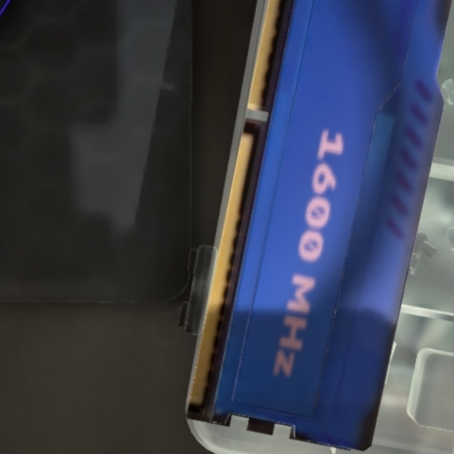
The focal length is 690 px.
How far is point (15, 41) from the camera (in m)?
0.170
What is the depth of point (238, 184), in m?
0.120
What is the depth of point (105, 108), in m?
0.171
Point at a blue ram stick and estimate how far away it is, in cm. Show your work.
Location: (341, 92)
Edges: (231, 184), (419, 222)
Apparent size = sqrt((419 - 231)**2 + (222 - 184)**2) = 192 px
True size ~ 3.3 cm
Distance = focal length * true size / apparent size = 690 * 3.3 / 192 = 11.9 cm
